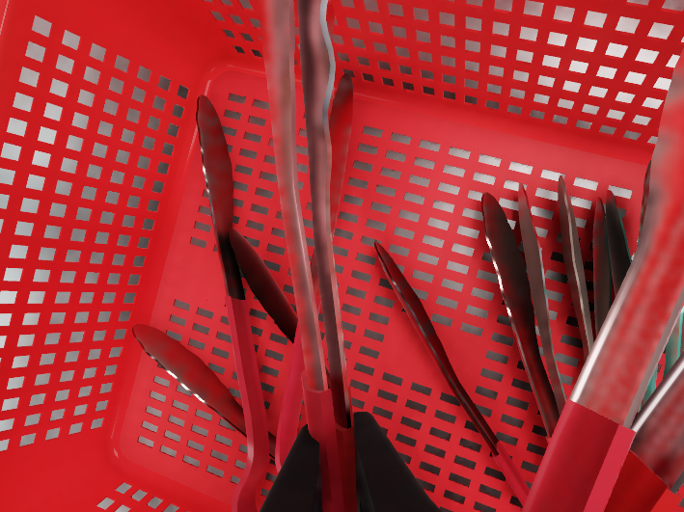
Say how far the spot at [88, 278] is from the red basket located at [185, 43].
About 6.3 inches.
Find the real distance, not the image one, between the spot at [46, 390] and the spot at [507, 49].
About 11.3 inches.
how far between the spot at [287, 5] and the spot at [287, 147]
About 0.9 inches.
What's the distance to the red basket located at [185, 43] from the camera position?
About 12.9 inches.
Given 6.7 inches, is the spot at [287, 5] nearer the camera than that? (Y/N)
Y.
